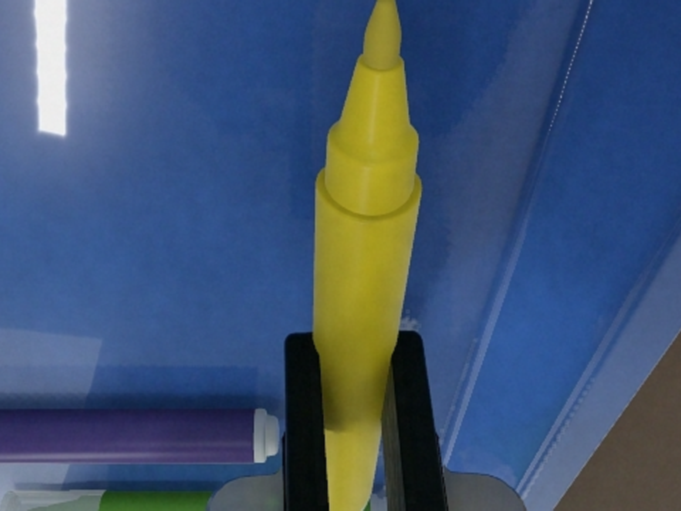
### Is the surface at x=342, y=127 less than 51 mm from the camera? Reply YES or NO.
NO

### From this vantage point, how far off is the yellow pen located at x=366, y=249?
91 mm

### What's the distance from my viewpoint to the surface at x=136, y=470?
215 mm

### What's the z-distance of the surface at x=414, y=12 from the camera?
104 mm

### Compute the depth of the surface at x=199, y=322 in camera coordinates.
159 mm

